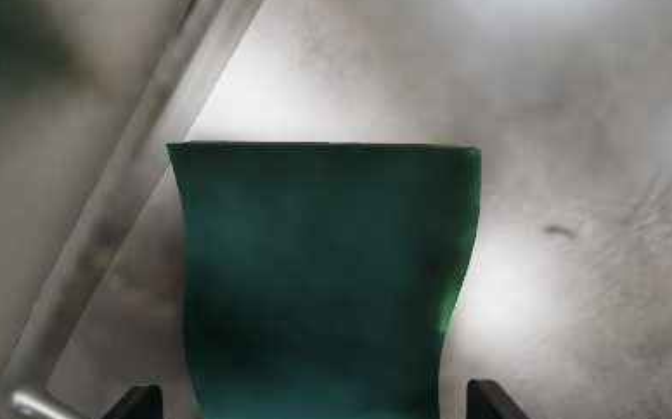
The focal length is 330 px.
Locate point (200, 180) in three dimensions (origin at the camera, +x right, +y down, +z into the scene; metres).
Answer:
(-0.033, -0.007, 0.077)

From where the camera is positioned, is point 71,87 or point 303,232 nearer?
point 71,87

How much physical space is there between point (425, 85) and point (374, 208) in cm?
3.3

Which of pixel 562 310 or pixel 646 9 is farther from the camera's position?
pixel 562 310

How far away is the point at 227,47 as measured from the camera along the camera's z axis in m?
0.079

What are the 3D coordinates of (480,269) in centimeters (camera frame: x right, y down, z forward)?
(4.1, 1.7, 9.9)

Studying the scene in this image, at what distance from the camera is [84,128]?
2.56 inches

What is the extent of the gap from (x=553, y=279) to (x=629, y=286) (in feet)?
0.071

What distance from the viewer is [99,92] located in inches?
2.46

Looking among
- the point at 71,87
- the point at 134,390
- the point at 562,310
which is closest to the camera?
the point at 71,87

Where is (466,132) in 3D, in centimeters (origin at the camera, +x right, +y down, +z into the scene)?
(3.3, -1.9, 8.7)

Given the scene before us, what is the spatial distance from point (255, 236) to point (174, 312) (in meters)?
0.046

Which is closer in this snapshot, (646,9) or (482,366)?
(646,9)

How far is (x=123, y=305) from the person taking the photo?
0.101m

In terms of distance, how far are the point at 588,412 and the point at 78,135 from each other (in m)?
0.167

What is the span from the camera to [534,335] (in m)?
0.106

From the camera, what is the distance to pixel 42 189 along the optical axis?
0.215ft

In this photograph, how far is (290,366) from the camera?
0.304ft

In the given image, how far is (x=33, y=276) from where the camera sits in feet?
0.272

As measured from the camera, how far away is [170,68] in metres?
0.076

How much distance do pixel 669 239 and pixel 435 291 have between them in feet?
0.219

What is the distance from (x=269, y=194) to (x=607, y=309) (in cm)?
10.4

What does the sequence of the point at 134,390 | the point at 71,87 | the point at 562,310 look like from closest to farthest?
1. the point at 71,87
2. the point at 134,390
3. the point at 562,310
